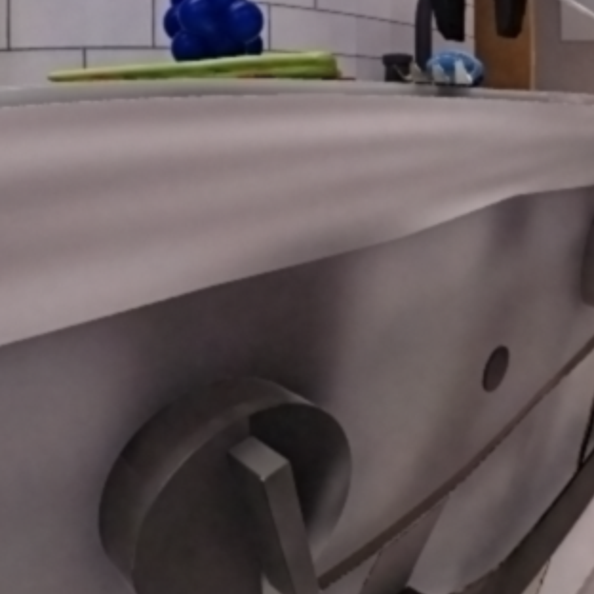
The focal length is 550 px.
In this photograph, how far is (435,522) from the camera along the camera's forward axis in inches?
5.98

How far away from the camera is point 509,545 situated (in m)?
0.22

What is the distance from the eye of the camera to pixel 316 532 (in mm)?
91

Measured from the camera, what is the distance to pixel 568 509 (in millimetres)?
220

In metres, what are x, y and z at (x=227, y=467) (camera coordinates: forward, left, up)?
(0.073, 0.009, -0.023)

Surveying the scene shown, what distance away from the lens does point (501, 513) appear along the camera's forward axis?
196 millimetres

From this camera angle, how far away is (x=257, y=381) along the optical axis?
8.5 cm

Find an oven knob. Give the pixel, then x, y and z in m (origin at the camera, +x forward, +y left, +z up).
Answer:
(235, 534), at (0.077, 0.009, -0.035)

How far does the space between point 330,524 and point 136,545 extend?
0.04 metres

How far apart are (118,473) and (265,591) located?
3.6 cm

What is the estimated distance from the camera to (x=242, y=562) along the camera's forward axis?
80mm

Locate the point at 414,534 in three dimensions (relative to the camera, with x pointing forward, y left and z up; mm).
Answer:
(144, -32, -67)

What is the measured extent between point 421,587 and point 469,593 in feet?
0.05

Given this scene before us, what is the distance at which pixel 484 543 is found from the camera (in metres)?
0.19
